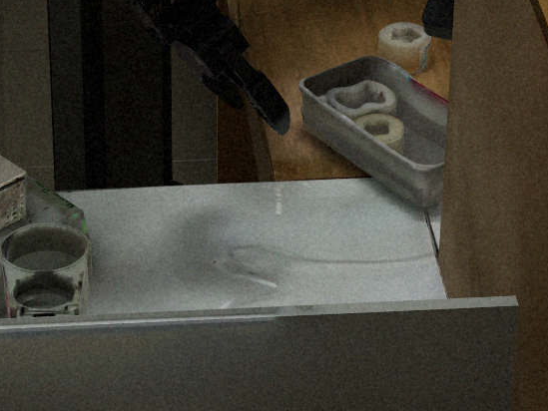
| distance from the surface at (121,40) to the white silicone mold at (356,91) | 41 cm |
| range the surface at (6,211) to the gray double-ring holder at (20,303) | 32 cm |
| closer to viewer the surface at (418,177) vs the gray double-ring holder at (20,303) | The gray double-ring holder at (20,303) |
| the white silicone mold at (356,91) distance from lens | 306 cm |
